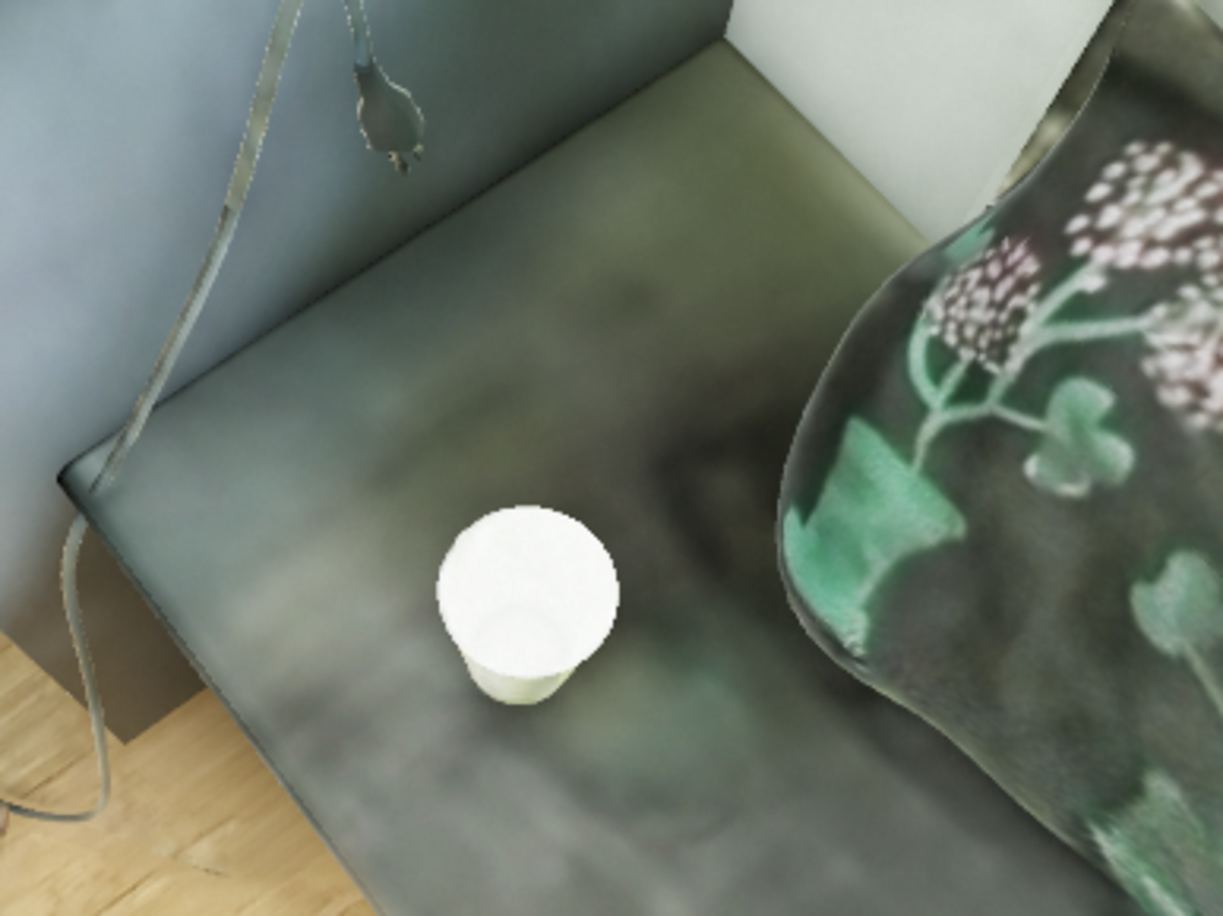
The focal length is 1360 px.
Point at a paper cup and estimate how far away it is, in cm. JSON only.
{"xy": [516, 645], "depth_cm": 77.9}
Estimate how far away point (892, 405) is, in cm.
68.7
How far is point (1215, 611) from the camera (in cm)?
58.0
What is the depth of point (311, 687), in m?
0.784
